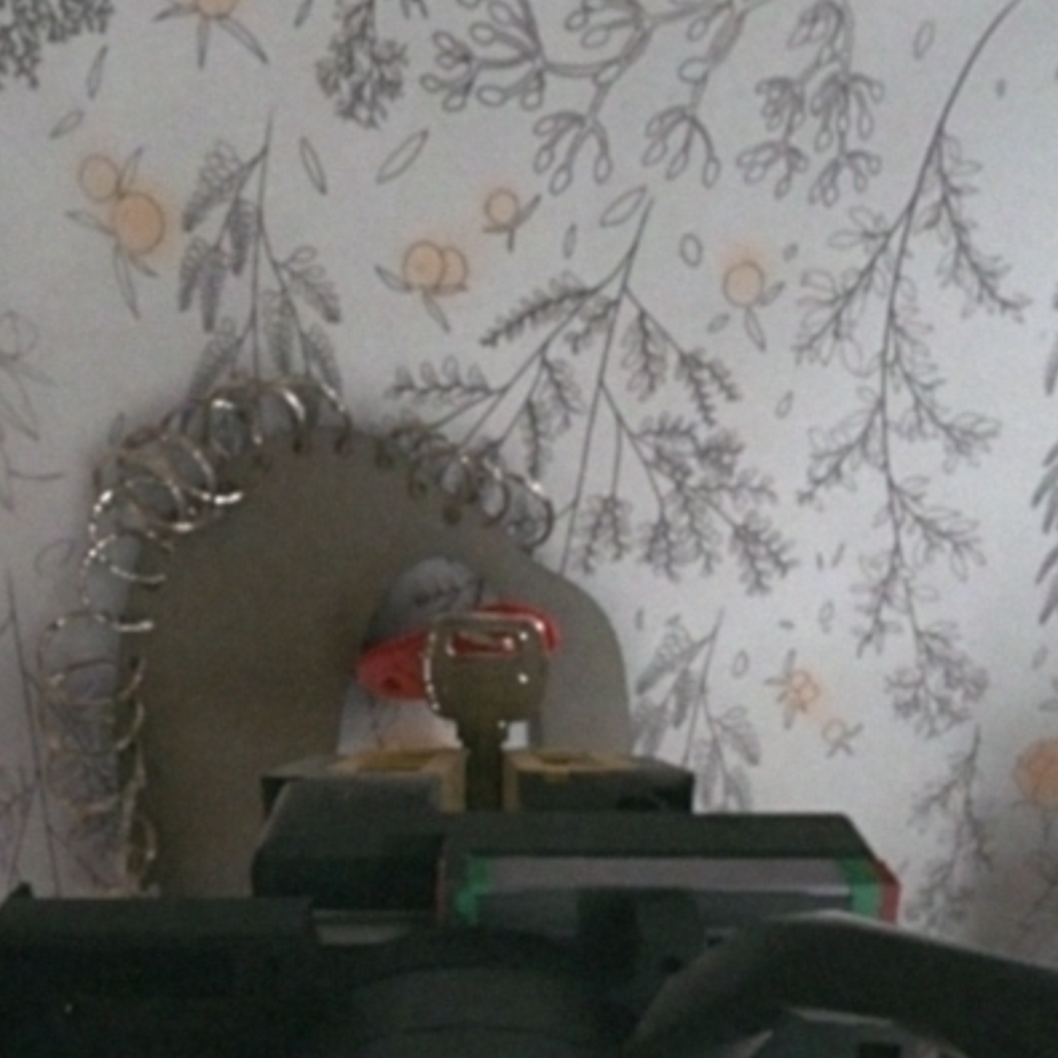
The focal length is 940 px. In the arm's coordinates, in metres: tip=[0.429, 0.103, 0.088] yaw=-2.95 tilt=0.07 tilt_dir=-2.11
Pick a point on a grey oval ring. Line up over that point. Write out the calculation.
Grey oval ring: pixel (220, 703)
Going straight down, the gripper lands at: (476, 719)
Gap right in the picture: about -0.059 m
Gap up in the picture: about 0.006 m
Picture right, in the arm's axes = (cos(yaw), sin(yaw)) = (cos(-2.95), sin(-2.95)) = (-0.982, -0.190)
Picture up, in the arm's axes = (-sin(yaw), cos(yaw)) = (0.190, -0.982)
Move = gap right * picture right + gap up * picture up = -0.059 * (-0.982, -0.190) + 0.006 * (0.190, -0.982) = (0.059, 0.005) m
Target = tip + move = (0.429, 0.103) + (0.059, 0.005) = (0.488, 0.108) m
Distance to move = sqrt(0.059^2 + 0.005^2) = 0.059 m
Lined up to begin with (within 0.02 m)? 0.059 >= 0.02, so no
